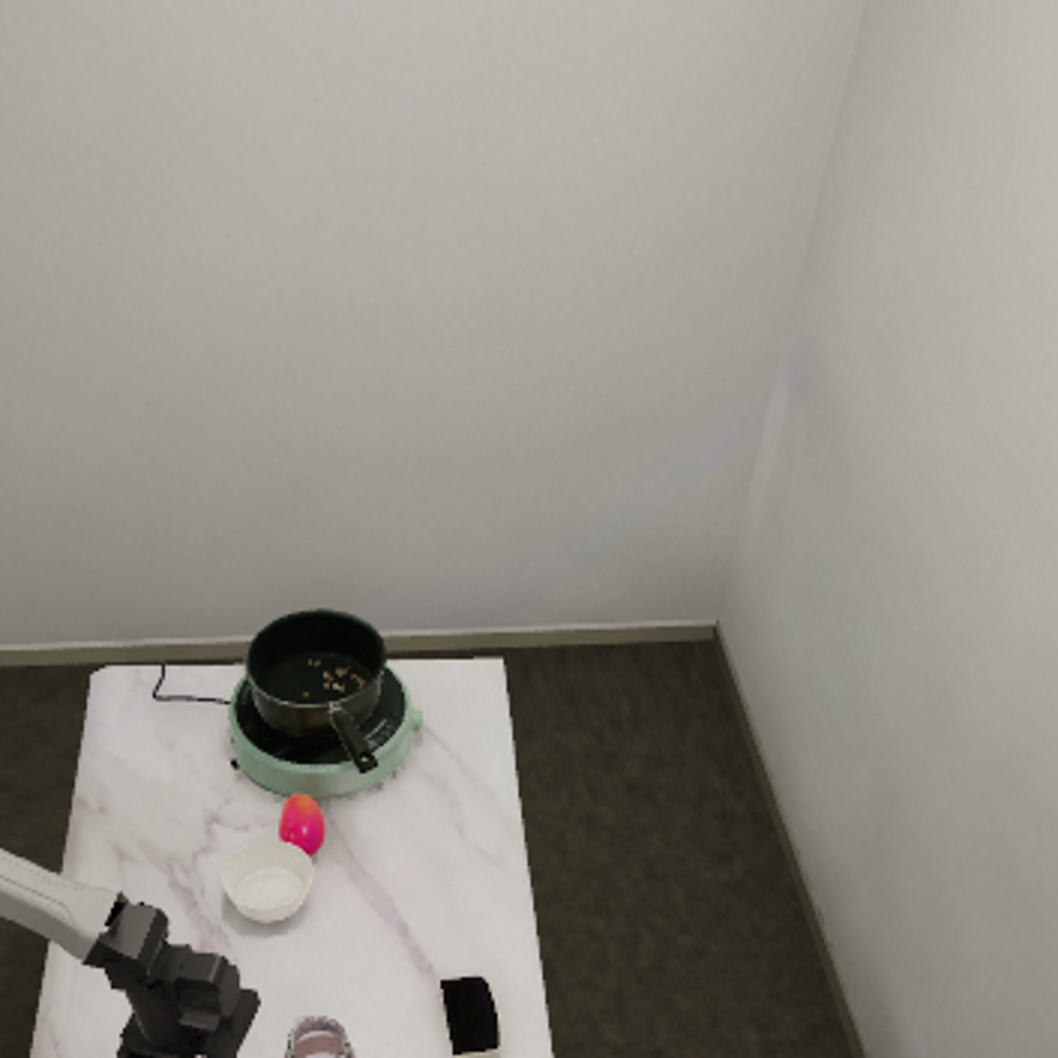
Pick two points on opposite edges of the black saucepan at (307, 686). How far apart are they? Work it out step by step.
True size ≈ 20.5 cm
Endpoints: (249, 682), (380, 693)
Size in the image = √((380 − 249)² + (693 − 682)²) = 131 px
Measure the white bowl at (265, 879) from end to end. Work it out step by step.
True size ≈ 12.0 cm
Endpoints: (222, 882), (311, 882)
Size in the image = 311 − 222 = 89 px
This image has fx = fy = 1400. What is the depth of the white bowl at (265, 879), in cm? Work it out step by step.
Depth = focal length × true size ÷ size in the image = 1400 × 12.0 ÷ 89 = 188.8 cm
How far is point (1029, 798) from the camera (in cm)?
196.4
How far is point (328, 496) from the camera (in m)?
2.977
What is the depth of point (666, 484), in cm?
307.8
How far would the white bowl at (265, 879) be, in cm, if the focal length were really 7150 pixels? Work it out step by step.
Depth = focal length × true size ÷ size in the image = 7150 × 12.0 ÷ 89 = 964.0 cm
